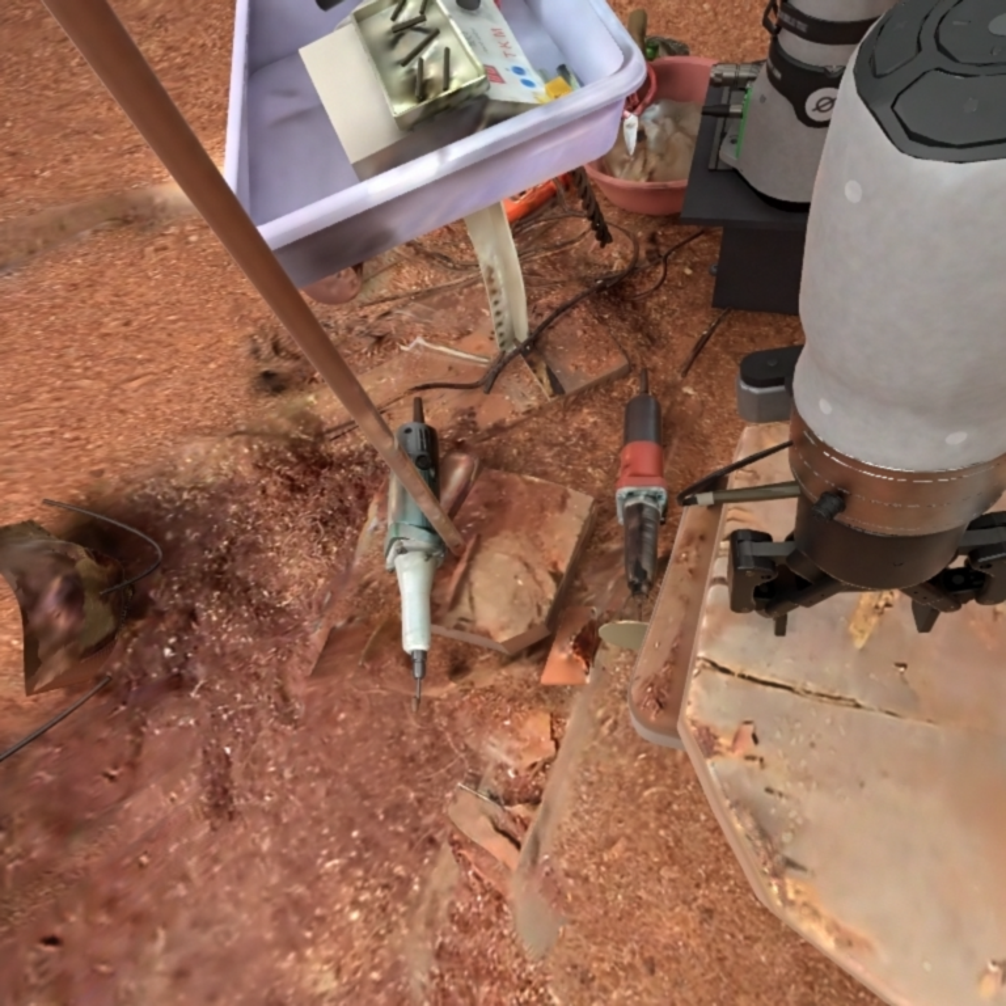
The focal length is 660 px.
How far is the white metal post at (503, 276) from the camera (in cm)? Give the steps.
Actual size ≈ 5.0 cm
Edge pixels: (484, 282), (521, 272)
Apparent size = √((521 − 484)² + (282 − 272)²) = 38 px
Depth = focal length × actual size ÷ apparent size = 660 × 5.0 ÷ 38 = 86.8 cm
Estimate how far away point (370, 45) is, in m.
0.52
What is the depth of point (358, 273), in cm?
104.4
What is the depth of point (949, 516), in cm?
26.4
